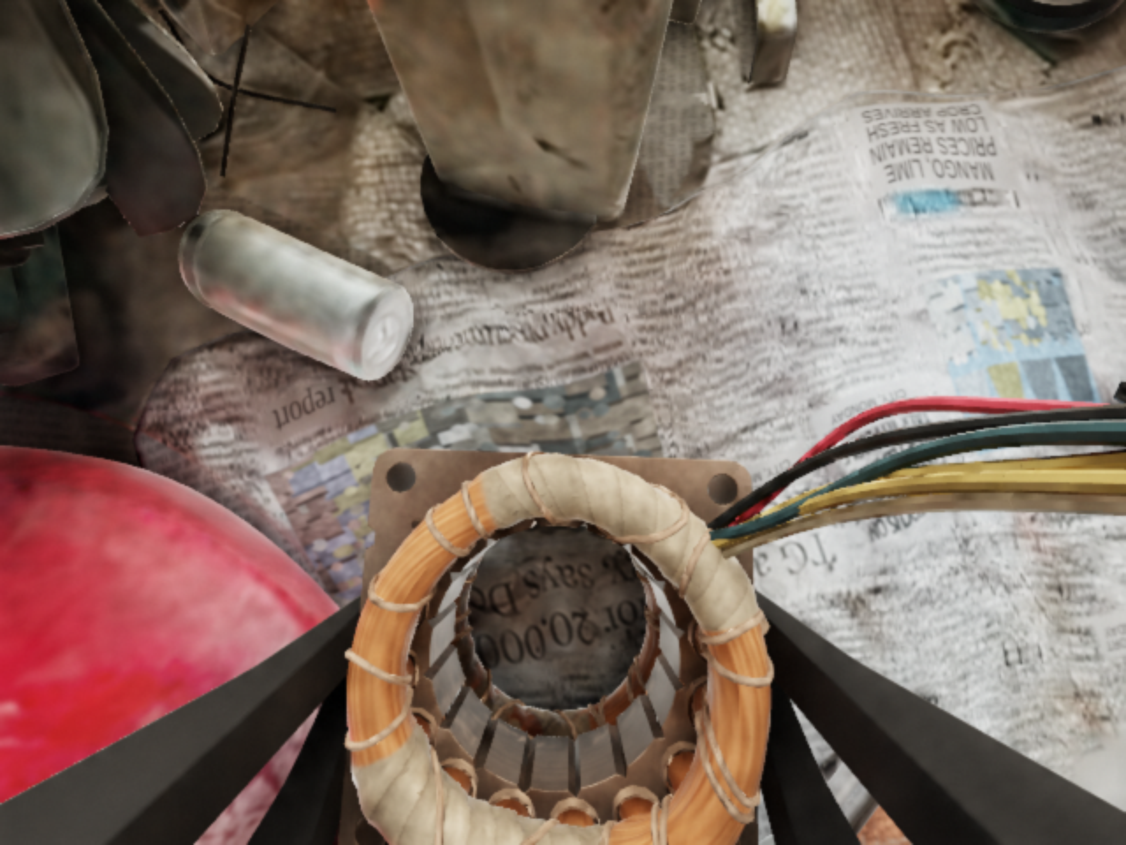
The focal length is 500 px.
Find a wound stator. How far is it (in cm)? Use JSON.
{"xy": [599, 771], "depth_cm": 9.4}
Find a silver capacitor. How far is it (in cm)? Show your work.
Position in the image: (365, 345)
Opposite edges: (273, 339), (314, 246)
Apparent span = √((314 − 273)² + (339 − 246)²) = 102 px
Actual span ≈ 2.6 cm
Distance from the camera = focal length × actual span / apparent span = 500 × 2.6 / 102 = 12.7 cm
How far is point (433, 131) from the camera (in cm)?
12.5
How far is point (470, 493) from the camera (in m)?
0.08
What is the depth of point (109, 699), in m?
0.10
